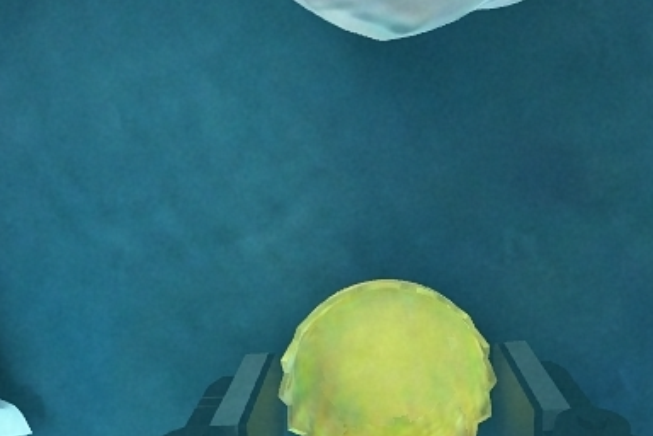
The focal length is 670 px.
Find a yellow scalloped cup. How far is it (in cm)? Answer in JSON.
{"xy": [363, 411], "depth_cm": 16.8}
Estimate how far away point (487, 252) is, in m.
0.17
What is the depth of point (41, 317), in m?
0.17
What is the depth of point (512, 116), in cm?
16.0
